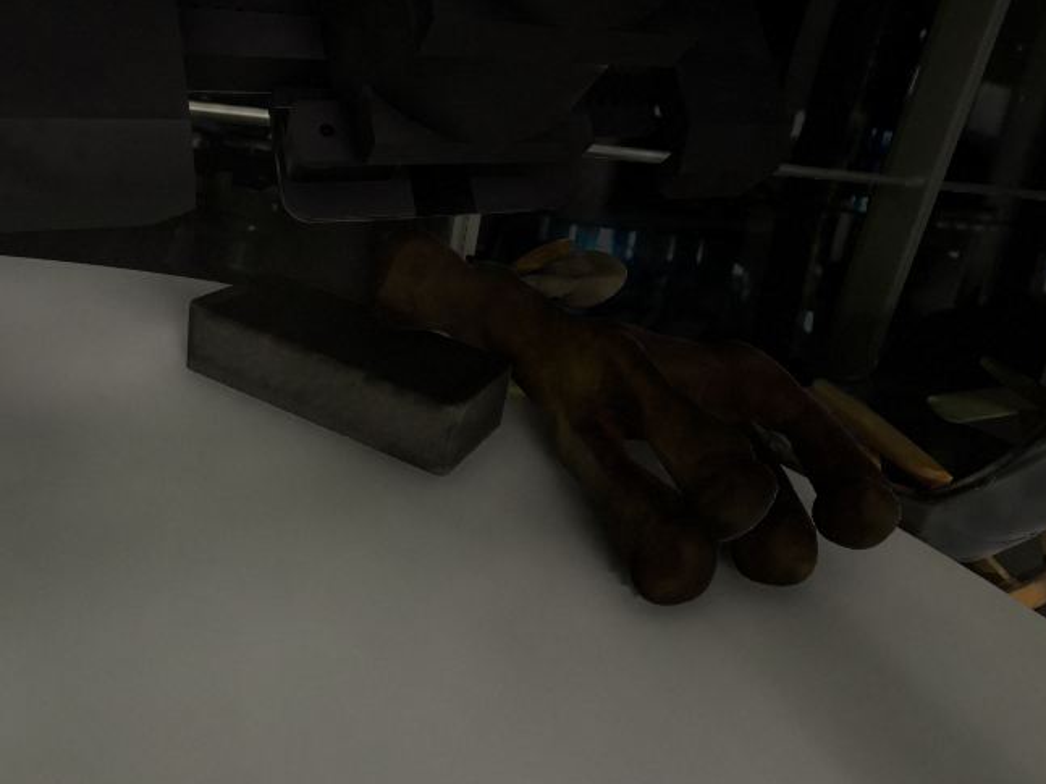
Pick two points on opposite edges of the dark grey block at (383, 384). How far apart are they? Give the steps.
Physical size ≈ 13.1 cm
Edges: (189, 311), (497, 427)
Apparent size = √((497 - 189)² + (427 - 311)²) = 329 px
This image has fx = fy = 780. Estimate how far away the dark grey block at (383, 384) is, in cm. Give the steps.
Depth = focal length · physical size / apparent size = 780 · 13.1 / 329 = 31.1 cm
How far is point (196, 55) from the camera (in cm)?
14.8
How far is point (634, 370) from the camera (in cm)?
28.9
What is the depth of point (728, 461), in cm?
25.9
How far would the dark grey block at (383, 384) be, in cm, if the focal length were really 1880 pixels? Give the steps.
Depth = focal length · physical size / apparent size = 1880 · 13.1 / 329 = 74.9 cm
